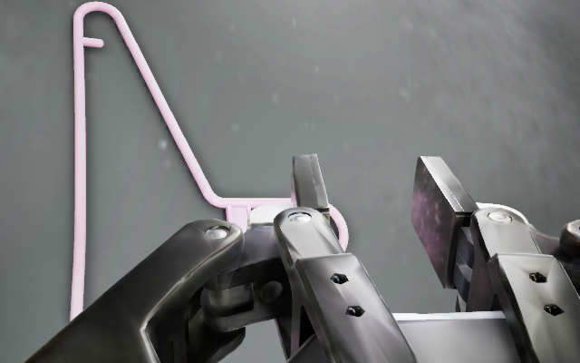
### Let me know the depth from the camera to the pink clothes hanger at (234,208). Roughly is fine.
Looks like 43 centimetres.

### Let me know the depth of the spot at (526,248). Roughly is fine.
Looks like 12 centimetres.

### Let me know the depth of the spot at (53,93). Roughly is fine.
Looks like 42 centimetres.

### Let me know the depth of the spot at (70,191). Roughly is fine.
Looks like 39 centimetres.

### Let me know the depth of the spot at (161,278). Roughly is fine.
Looks like 11 centimetres.

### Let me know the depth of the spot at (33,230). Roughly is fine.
Looks like 37 centimetres.

